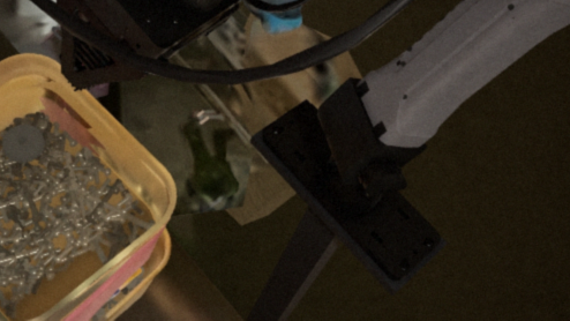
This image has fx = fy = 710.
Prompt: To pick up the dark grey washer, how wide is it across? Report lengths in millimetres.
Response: The dark grey washer measures 32mm across.

